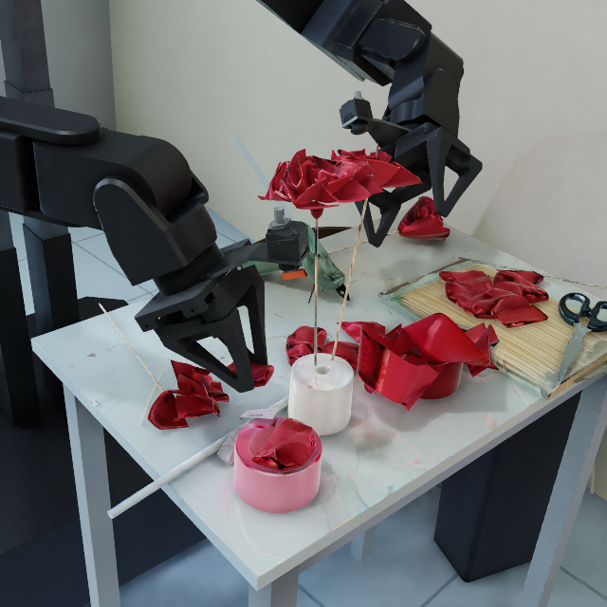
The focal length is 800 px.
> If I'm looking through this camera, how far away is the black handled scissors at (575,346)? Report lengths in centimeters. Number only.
86.2
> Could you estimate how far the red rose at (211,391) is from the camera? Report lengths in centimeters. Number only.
76.8
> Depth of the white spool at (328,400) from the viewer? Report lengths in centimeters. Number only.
73.4
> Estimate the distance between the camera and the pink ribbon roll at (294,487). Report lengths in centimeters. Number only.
65.6
